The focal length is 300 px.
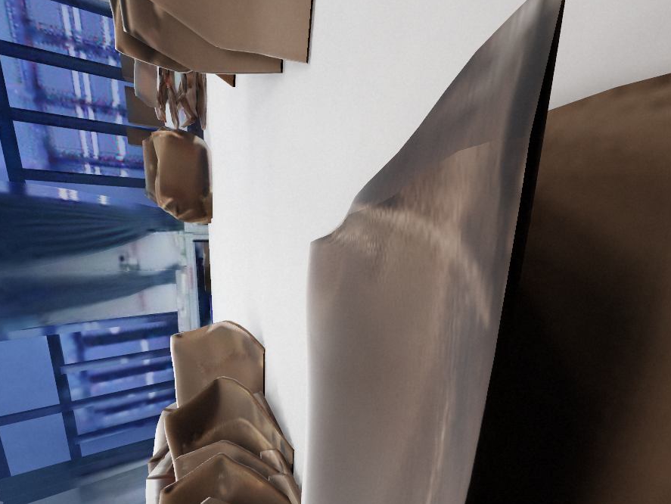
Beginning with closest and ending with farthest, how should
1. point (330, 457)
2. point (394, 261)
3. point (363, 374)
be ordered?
point (394, 261)
point (363, 374)
point (330, 457)

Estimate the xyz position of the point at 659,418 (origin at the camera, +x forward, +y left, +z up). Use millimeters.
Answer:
(52, -70, -36)

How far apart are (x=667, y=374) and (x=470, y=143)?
0.067 m

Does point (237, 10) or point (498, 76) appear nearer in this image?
point (498, 76)

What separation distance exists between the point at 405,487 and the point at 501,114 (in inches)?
4.42

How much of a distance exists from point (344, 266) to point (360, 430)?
107mm

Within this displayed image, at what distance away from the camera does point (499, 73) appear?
0.060 metres

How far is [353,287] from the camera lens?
0.640ft

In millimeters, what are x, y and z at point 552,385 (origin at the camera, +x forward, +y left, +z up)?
(74, -63, -38)

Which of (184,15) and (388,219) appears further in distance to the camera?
(184,15)

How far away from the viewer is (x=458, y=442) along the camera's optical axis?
2.21 inches

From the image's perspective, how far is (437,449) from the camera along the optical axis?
7.1 centimetres

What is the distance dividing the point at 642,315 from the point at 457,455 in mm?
54

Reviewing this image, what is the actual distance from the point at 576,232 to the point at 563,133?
32 mm

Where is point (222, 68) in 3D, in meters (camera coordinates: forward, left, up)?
(0.492, 0.156, 0.268)

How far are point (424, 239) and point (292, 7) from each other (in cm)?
34.5

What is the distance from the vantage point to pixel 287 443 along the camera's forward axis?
1.495 feet

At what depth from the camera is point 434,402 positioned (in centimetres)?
8.2

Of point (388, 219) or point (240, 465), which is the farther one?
point (240, 465)

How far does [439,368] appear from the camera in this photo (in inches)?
3.26

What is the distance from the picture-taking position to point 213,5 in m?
0.435

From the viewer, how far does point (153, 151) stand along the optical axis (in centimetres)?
171.0

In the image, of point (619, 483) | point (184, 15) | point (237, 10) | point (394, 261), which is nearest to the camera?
point (619, 483)
